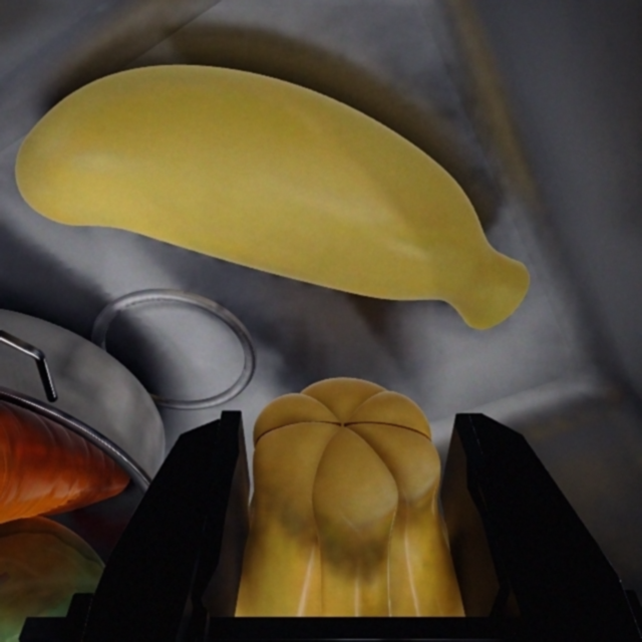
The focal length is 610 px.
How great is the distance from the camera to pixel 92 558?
0.505 feet

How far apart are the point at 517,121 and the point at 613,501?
0.095m

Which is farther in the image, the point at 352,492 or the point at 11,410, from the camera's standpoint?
the point at 11,410

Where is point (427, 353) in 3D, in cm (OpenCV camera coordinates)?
(2.8, 0.9, 16.0)

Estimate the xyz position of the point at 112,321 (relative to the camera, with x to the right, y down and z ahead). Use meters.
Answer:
(-0.053, 0.000, 0.155)

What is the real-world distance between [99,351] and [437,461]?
0.092 m

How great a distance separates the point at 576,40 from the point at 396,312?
0.280 feet

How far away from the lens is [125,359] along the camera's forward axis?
6.46 inches

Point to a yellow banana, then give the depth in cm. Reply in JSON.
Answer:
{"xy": [345, 221], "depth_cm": 9.8}

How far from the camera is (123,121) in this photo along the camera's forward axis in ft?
0.308

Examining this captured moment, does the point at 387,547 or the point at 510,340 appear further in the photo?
the point at 510,340

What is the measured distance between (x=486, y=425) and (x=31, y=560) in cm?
10.6

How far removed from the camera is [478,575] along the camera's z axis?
0.101 metres

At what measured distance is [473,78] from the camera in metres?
0.113

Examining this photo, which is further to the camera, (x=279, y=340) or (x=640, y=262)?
(x=279, y=340)

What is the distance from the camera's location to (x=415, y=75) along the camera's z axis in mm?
114

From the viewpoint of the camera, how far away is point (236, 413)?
4.62 inches

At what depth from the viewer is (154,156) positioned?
0.093 m
